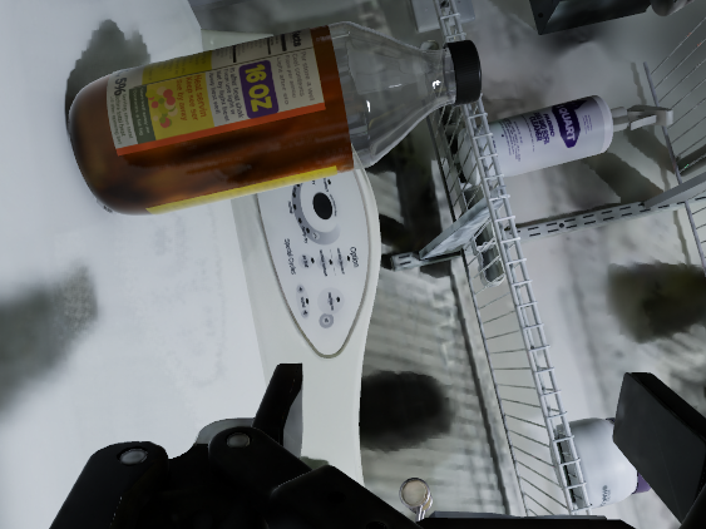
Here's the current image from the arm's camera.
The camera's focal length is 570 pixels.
The span of the bottle located at (207, 137) along its longest direction is 18 cm.
Edge to edge, the bottle located at (207, 137) spans 7 cm.
Relative to the camera, the white bottle located at (593, 136) sits at a depth of 78 cm.
